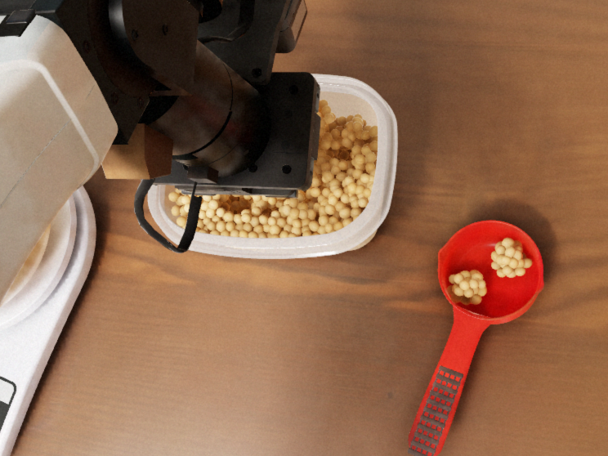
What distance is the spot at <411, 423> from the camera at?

483 mm

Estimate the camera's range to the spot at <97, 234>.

595 mm

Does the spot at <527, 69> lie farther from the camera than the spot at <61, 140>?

yes

